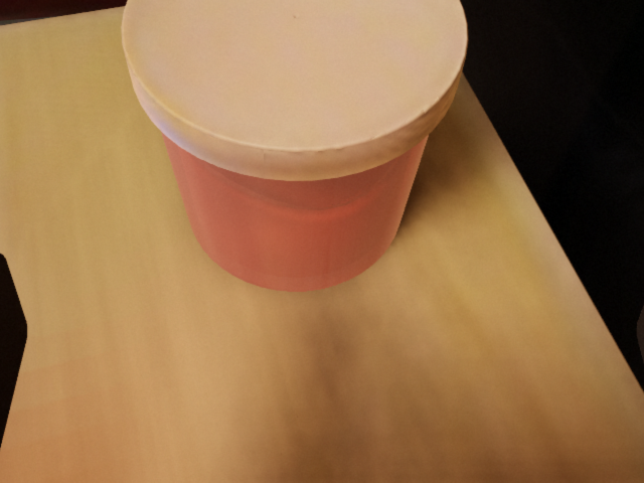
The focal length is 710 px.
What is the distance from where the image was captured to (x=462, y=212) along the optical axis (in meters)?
0.201

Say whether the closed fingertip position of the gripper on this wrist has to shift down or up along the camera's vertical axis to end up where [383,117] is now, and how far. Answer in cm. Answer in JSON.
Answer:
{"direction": "up", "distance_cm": 3.0}

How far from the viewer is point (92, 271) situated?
18.7 cm

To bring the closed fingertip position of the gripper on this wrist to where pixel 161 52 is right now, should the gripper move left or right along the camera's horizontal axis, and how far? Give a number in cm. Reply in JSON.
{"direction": "left", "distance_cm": 3.3}

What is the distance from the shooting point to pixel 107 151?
20.9 cm

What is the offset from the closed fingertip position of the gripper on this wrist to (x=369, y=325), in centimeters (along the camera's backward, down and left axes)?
(-8.6, 1.5, -1.1)

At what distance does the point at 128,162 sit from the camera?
8.14 inches

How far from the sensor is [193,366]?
174 millimetres

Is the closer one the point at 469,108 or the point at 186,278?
the point at 186,278

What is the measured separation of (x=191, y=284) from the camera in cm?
18.6

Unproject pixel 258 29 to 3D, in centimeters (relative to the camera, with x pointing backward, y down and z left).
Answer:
(-14.3, -4.3, 1.3)

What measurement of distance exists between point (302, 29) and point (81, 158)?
9.4 centimetres

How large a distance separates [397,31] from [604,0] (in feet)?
0.835

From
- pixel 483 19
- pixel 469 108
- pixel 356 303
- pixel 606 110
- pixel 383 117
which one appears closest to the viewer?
pixel 383 117

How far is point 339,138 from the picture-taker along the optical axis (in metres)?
0.128

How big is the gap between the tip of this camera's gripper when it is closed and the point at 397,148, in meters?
0.049

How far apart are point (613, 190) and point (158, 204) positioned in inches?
12.40

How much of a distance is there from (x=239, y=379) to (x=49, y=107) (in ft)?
0.354

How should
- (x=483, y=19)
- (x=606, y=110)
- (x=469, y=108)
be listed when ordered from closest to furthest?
(x=469, y=108) → (x=606, y=110) → (x=483, y=19)

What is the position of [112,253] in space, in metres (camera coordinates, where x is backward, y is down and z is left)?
(-0.190, 0.003, 0.056)

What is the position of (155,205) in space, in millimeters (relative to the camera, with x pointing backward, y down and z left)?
(-199, -10, 47)

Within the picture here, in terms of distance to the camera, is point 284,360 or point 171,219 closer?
point 284,360

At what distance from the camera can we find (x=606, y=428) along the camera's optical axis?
0.555ft

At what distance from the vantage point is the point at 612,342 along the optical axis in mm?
181

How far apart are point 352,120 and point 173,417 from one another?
84 millimetres

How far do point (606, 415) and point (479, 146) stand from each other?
0.086 meters

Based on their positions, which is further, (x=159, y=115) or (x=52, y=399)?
(x=52, y=399)
